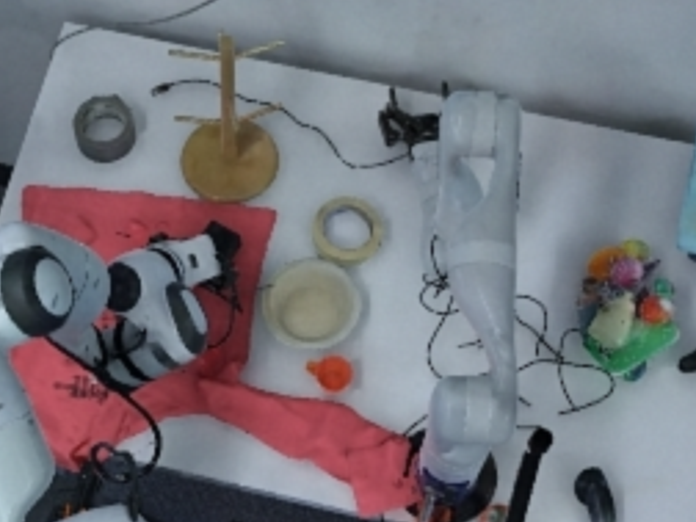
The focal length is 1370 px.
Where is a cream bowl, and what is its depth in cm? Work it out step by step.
Location: (319, 302)
Opposite edges: (276, 339), (344, 270)
Span in pixels = √((344 - 276)² + (339 - 270)²) = 97 px
Physical span ≈ 16.2 cm
Distance = focal length · physical span / span in pixels = 1370 · 16.2 / 97 = 228.8 cm
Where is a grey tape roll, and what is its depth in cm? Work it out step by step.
Location: (106, 106)
Opposite edges: (99, 97), (109, 162)
Span in pixels = √((109 - 99)² + (162 - 97)²) = 66 px
Physical span ≈ 11.4 cm
Distance = focal length · physical span / span in pixels = 1370 · 11.4 / 66 = 236.6 cm
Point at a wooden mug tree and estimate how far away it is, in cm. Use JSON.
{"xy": [238, 169], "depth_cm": 230.3}
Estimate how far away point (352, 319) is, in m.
2.172
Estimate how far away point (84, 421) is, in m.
2.160
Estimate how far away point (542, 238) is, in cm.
225.6
